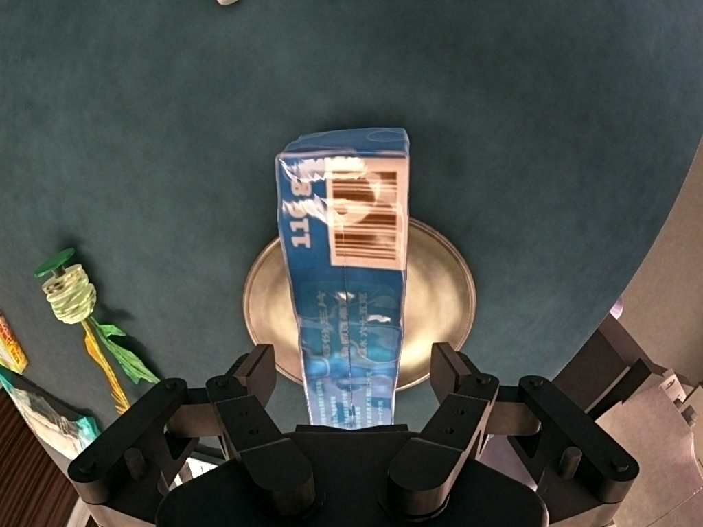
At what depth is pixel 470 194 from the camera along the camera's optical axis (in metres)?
0.163

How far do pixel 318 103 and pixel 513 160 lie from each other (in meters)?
0.105

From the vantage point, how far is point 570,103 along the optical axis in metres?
0.135

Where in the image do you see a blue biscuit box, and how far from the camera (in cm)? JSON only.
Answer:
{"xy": [345, 177], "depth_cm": 9.8}

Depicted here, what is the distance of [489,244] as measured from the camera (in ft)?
0.580

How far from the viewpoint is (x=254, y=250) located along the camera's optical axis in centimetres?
17.9

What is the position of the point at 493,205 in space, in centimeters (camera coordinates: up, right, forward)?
(3.2, 7.8, 16.5)

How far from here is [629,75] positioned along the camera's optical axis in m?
0.121

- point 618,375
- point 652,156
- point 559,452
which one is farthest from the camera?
point 618,375

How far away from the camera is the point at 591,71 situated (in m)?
0.124

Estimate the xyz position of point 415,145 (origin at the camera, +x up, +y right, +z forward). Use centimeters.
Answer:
(5.8, 3.2, 15.1)

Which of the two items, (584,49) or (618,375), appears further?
(618,375)

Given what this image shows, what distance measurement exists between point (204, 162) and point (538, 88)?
0.594 feet

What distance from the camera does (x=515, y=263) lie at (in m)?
0.183

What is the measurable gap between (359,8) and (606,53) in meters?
0.143

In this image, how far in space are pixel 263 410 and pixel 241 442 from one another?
0.048ft

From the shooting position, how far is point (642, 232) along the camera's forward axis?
0.557 feet

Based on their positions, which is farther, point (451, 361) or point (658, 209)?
point (658, 209)
